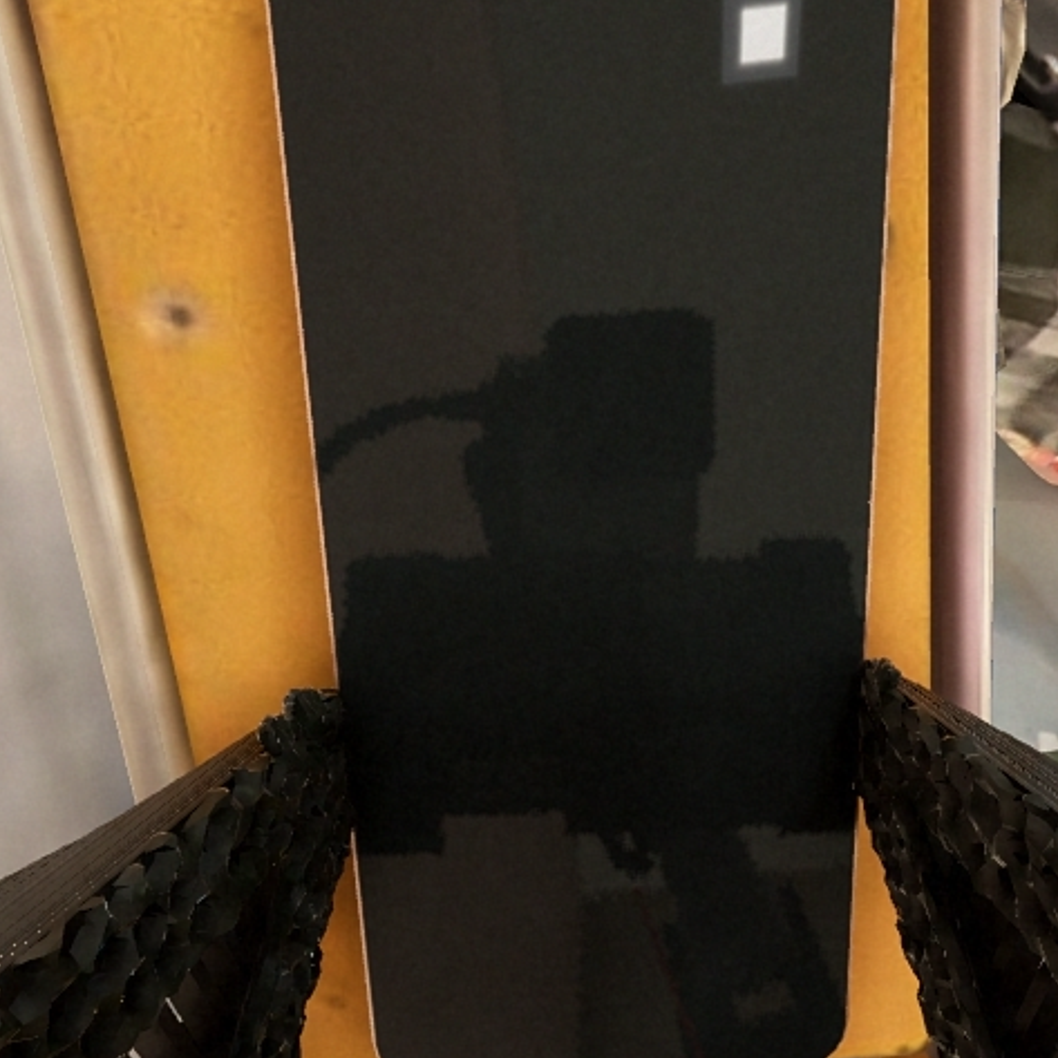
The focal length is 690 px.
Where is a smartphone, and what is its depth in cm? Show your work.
Position in the image: (562, 687)
Edges: (315, 488), (874, 488)
Size in pixels = 874 - 315 = 559 px
Actual size ≈ 7.2 cm
Depth = focal length * actual size / size in pixels = 690 * 7.2 / 559 = 8.9 cm
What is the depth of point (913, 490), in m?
0.099
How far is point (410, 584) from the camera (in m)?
0.091
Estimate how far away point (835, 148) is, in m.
0.082
